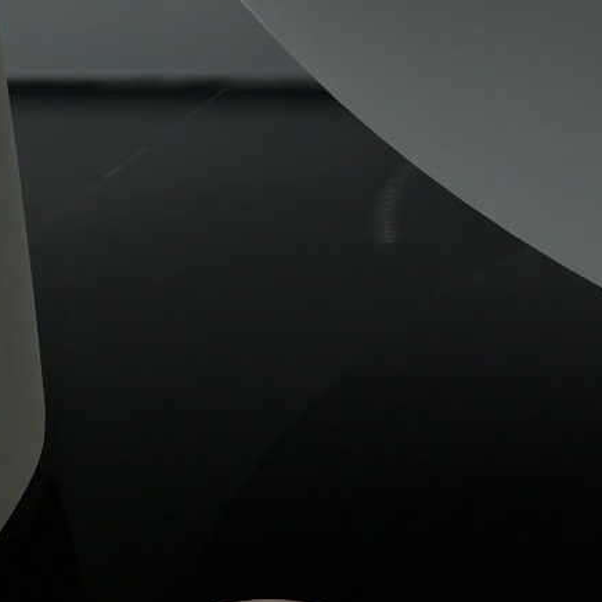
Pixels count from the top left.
Find the depth of the point at (72,231).
a. 0.031m b. 0.061m c. 0.236m d. 0.120m
c
Find the depth of the point at (208,235).
a. 0.141m b. 0.230m c. 0.086m
b
Find the depth of the point at (353,366).
a. 0.162m b. 0.309m c. 0.589m d. 1.123m
a
Find the depth of the point at (193,133).
a. 0.041m b. 0.168m c. 0.339m d. 0.083m
c
